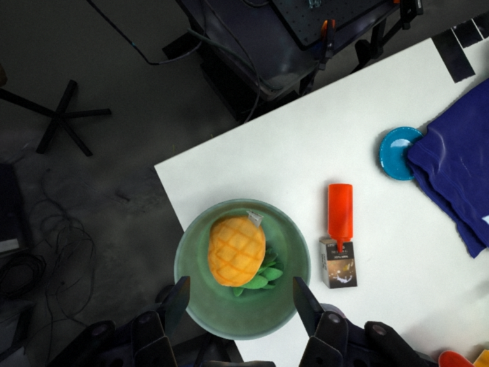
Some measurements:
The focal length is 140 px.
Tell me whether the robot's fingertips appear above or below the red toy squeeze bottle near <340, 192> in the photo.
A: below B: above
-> A
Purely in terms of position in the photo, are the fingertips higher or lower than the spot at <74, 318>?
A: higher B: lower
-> A
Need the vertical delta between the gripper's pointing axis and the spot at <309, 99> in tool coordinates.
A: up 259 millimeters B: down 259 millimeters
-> A
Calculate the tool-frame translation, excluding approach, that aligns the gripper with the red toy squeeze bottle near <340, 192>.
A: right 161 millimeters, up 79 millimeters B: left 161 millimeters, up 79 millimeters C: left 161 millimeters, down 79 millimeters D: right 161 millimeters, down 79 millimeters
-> A
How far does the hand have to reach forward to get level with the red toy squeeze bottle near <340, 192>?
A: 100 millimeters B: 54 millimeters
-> A
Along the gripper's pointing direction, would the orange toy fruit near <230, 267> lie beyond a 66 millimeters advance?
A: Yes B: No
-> B
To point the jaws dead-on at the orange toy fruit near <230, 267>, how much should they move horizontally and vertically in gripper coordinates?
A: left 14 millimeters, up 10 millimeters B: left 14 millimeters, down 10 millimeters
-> B
